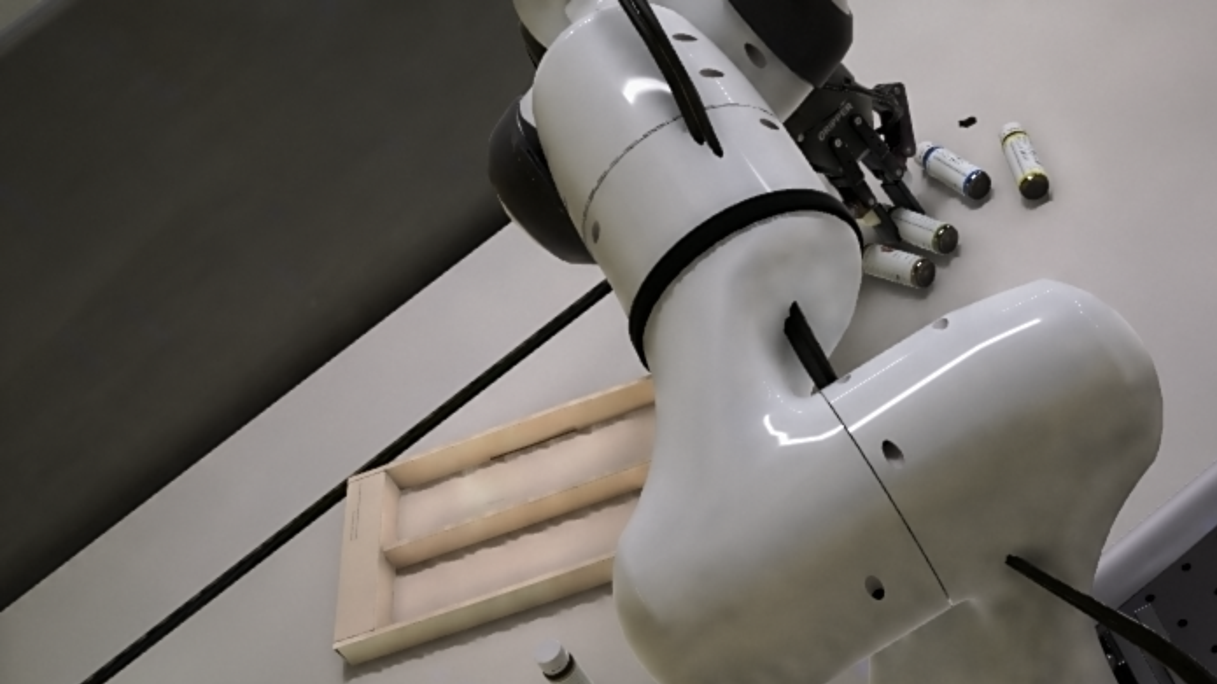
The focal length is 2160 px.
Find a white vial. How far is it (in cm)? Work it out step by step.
Location: (944, 235)
Edges: (893, 221), (957, 244)
Size in pixels = sqrt((957 - 893)^2 + (244 - 221)^2) = 68 px
True size ≈ 5.6 cm
Depth = focal length * true size / size in pixels = 2160 * 5.6 / 68 = 177.9 cm
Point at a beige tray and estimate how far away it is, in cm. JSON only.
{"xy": [587, 467], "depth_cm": 171.1}
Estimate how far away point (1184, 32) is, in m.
1.75
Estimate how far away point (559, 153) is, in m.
1.03
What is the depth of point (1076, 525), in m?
0.91
